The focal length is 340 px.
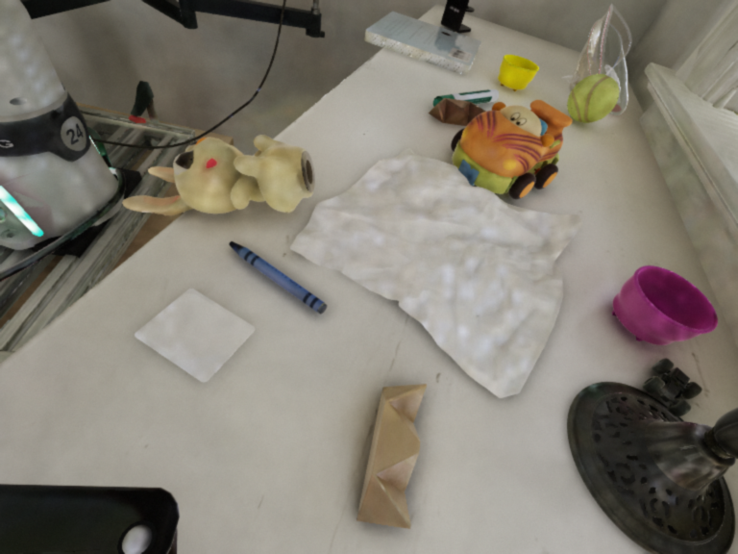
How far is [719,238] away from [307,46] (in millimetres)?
1048

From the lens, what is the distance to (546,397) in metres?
0.213

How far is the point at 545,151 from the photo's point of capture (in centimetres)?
33.3

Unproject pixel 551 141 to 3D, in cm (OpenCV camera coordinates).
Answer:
(17.0, -12.6, 31.5)

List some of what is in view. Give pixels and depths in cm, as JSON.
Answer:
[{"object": "tiny toy buggy", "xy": [671, 386], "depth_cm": 22.1}, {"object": "book", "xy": [439, 43], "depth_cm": 57.5}, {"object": "orange toy car", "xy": [496, 165], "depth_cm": 31.7}, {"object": "yellow cup", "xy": [519, 68], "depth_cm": 51.1}, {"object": "white crumpled cloth", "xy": [507, 289], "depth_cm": 25.4}, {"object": "white rectangular tile", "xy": [174, 336], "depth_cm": 19.0}]

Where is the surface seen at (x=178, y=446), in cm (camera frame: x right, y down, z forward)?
(-9.1, 8.0, 16.0)

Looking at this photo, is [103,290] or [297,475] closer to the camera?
[297,475]

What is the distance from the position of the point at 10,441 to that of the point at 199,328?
0.287ft

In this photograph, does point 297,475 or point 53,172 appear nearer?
point 297,475

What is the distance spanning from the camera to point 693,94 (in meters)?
0.462

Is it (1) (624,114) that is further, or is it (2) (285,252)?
(1) (624,114)

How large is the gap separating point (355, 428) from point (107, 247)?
1.450ft

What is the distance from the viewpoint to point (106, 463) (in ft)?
0.496

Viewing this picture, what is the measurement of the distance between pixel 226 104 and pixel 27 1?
668 mm

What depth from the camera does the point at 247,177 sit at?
23.5cm

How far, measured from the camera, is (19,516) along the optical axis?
57 millimetres

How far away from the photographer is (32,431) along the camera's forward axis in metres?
0.153

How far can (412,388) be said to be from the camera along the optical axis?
0.588ft
